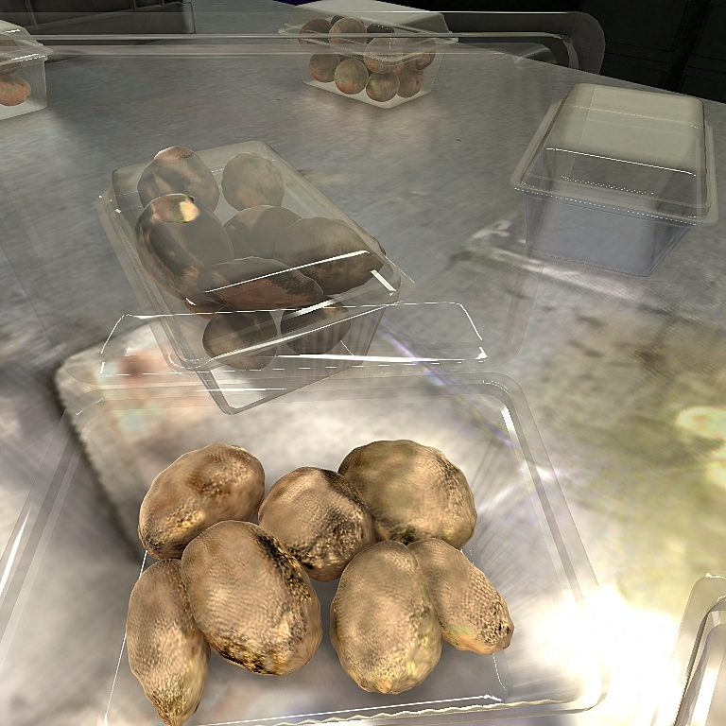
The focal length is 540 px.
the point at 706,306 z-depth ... 329 mm.
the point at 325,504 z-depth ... 184 mm.
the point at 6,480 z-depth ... 234 mm.
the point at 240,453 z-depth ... 200 mm.
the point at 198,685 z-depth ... 157 mm.
